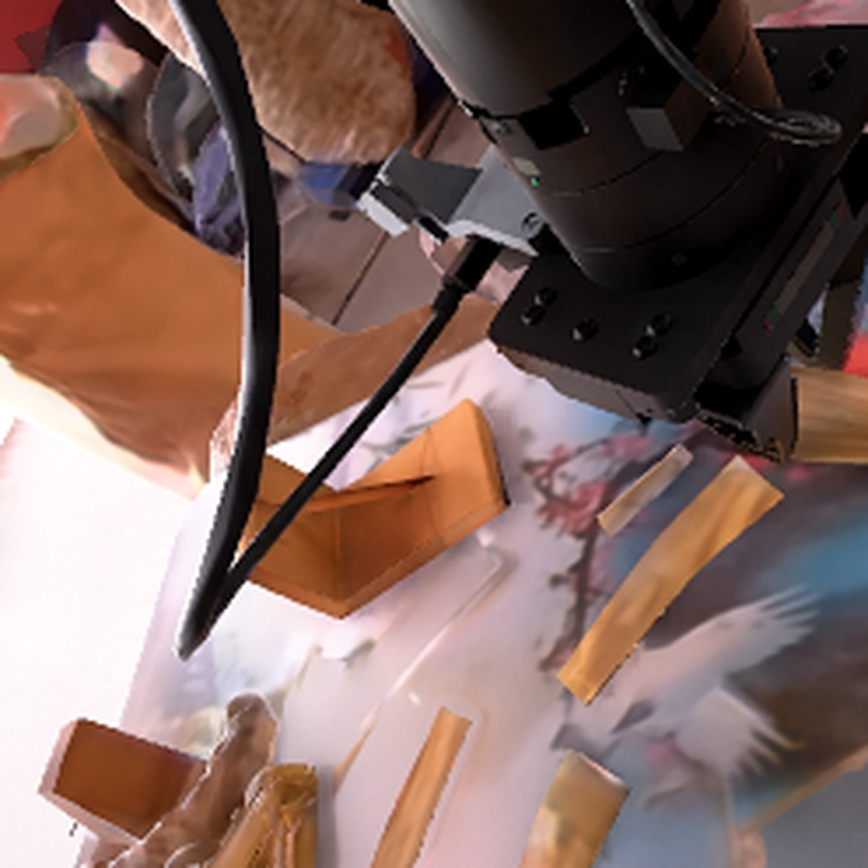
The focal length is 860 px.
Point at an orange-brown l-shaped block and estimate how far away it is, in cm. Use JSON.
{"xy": [376, 512], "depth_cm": 41.8}
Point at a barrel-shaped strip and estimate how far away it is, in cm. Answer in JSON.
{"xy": [834, 407], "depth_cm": 27.0}
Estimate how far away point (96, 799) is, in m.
0.431
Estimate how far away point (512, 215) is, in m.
0.228
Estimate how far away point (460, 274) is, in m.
0.265
